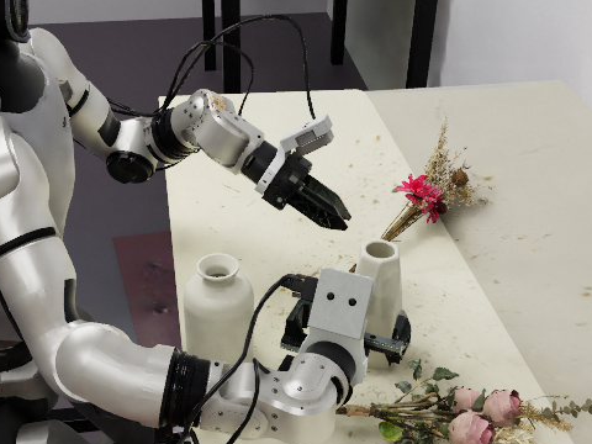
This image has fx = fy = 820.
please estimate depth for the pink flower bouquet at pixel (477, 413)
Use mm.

800mm

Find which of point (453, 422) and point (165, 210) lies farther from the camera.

Point (165, 210)

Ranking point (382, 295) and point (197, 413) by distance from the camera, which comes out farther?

Point (382, 295)

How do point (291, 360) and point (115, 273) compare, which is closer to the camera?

Point (291, 360)

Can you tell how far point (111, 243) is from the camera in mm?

2465mm

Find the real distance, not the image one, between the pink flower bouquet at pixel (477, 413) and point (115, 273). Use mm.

1694mm

